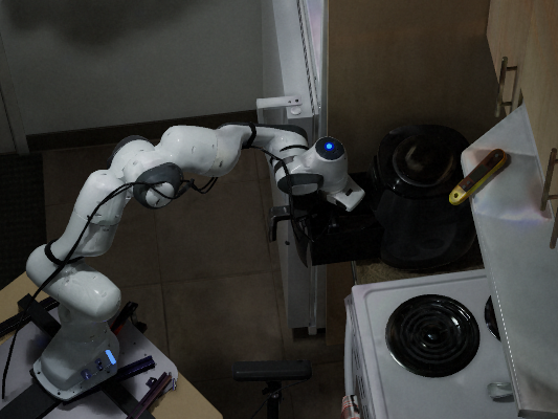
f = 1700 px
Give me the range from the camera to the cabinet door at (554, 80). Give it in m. 3.33 metres
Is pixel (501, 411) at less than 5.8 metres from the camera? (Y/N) Y
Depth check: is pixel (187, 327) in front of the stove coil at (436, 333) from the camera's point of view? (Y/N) N
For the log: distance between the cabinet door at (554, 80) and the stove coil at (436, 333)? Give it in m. 1.04 metres
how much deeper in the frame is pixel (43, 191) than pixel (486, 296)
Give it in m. 1.27 metres
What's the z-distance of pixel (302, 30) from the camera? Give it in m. 4.40 metres
